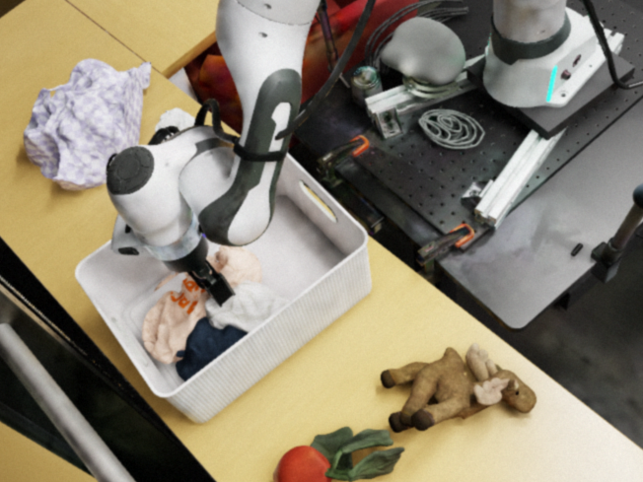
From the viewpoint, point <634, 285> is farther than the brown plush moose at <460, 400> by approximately 0.90 metres.
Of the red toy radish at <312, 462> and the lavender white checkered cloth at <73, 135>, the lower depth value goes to the red toy radish.
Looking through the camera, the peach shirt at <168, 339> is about 1.24 metres away.
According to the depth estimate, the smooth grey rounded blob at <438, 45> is 1.39 metres from the camera.
